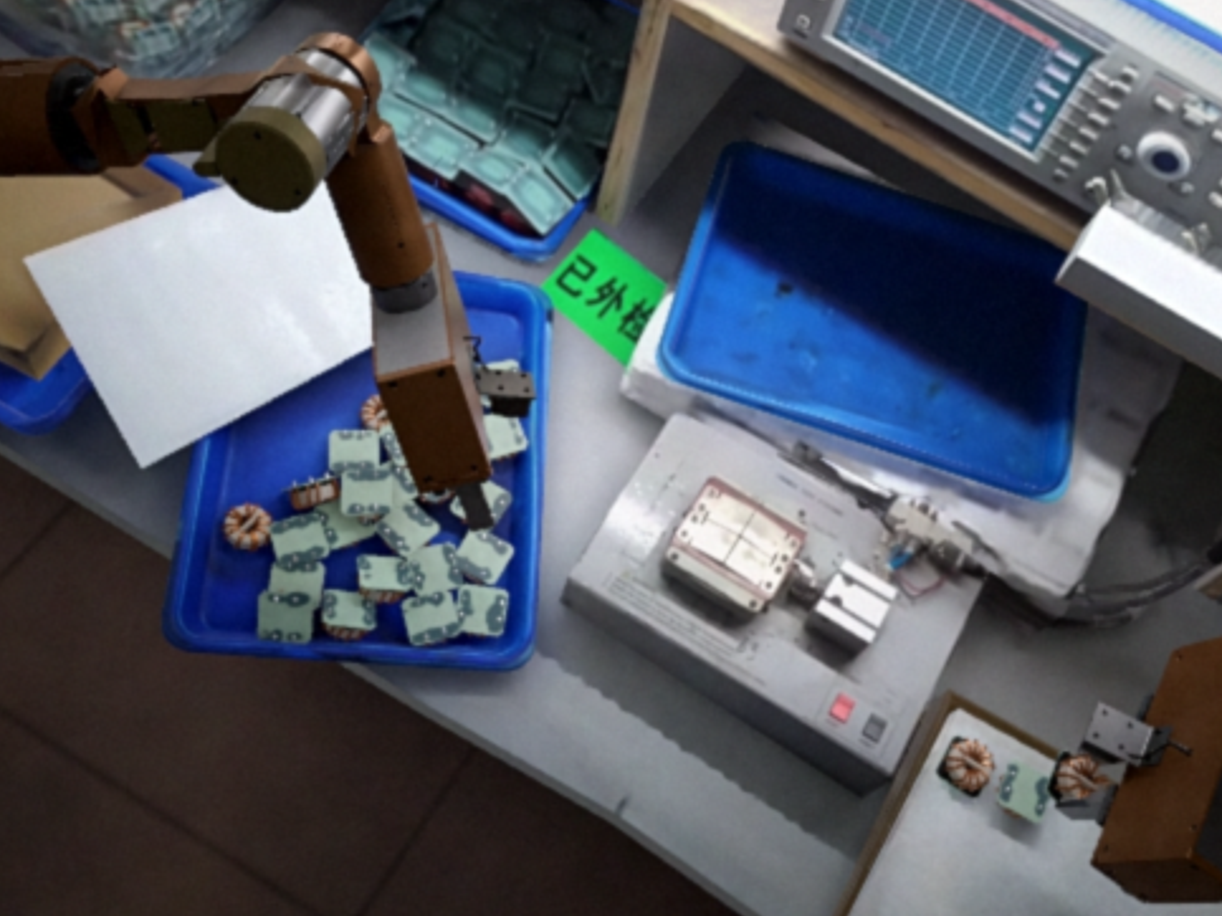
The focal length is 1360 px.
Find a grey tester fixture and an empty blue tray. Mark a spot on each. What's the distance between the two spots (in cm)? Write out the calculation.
Grey tester fixture: at (734, 590), depth ≈ 97.4 cm
Empty blue tray: at (818, 292), depth ≈ 113.0 cm
Difference in the image plane ≈ 24.6 cm
Depth difference = 113.0 − 97.4 = 15.6 cm
Straight-line distance = √(difference in the image plane² + depth difference²) = √(24.6² + 15.6²) = 29.1 cm
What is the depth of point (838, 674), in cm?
98.8
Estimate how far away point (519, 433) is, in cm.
105.4
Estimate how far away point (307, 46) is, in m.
0.677
